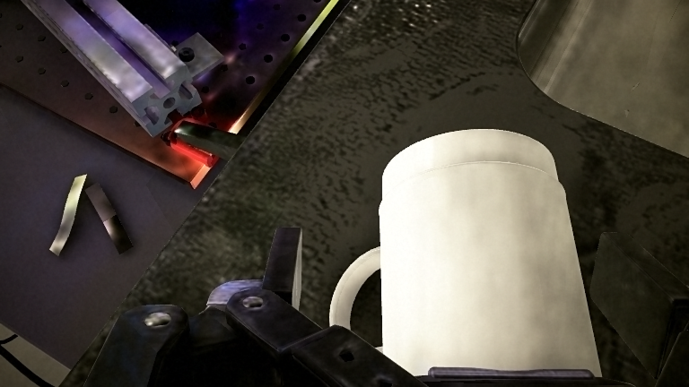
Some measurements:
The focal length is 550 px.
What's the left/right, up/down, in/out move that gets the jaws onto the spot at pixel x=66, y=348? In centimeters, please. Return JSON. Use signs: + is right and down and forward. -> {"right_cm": -21, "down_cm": 14, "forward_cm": 13}
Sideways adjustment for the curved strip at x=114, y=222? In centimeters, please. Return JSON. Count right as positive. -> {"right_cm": -19}
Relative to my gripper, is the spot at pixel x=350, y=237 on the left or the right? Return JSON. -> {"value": "left"}
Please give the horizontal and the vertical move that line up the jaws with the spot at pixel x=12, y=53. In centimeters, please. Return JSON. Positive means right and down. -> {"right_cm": -29, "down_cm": -2}
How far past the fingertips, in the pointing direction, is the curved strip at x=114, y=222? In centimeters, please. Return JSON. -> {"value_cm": 19}
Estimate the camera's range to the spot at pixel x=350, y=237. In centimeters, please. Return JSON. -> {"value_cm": 24}
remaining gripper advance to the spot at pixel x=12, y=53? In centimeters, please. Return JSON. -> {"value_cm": 29}
